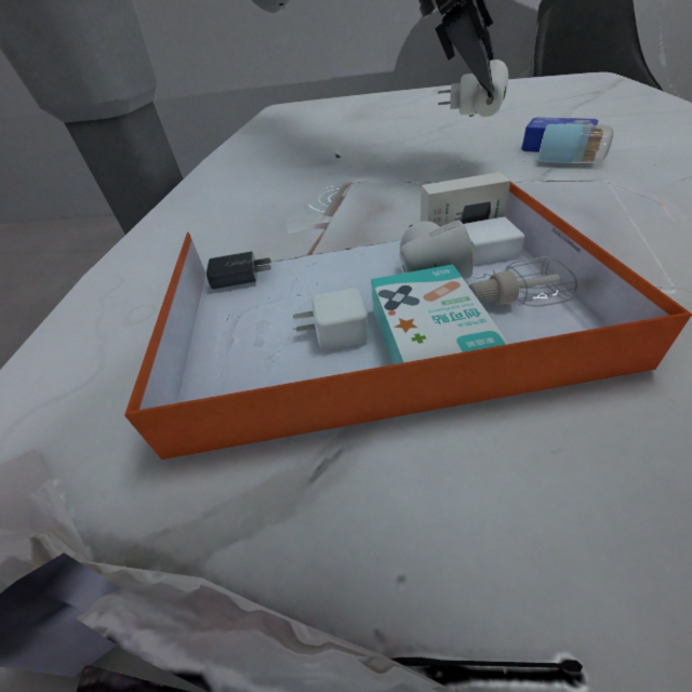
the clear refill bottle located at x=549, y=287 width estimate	4 cm.
